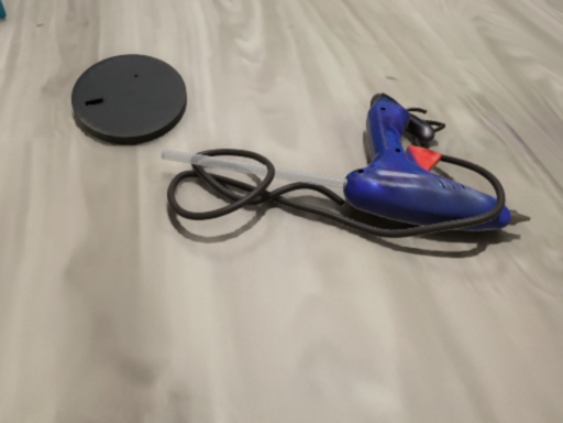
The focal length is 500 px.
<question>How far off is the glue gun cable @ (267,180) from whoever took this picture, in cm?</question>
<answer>31.6 centimetres.</answer>
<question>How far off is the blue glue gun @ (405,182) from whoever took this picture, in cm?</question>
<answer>31.3 centimetres.</answer>
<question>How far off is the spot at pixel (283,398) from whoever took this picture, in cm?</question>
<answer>24.6 centimetres.</answer>
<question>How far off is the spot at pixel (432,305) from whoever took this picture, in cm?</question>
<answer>28.7 centimetres.</answer>
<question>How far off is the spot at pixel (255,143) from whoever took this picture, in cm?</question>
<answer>38.0 centimetres.</answer>
